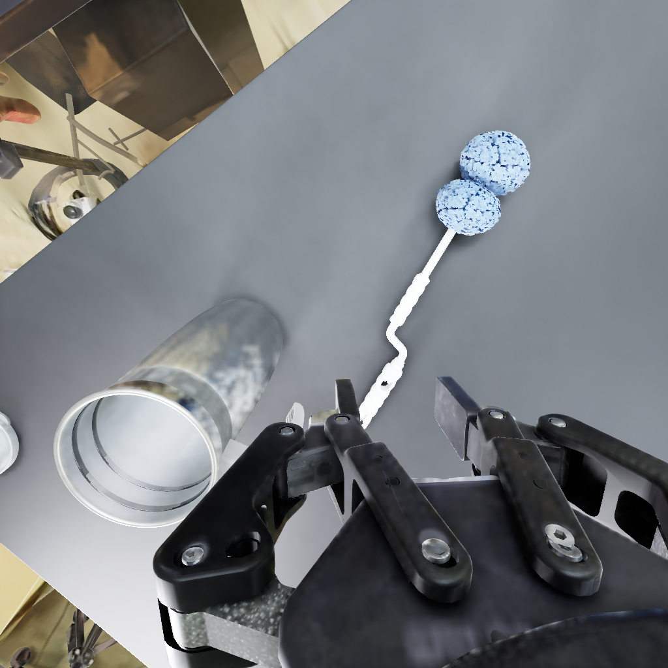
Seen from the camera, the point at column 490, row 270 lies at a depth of 0.382 metres.
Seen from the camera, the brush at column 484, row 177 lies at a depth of 0.306 metres.
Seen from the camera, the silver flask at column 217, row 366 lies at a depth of 0.226 metres.
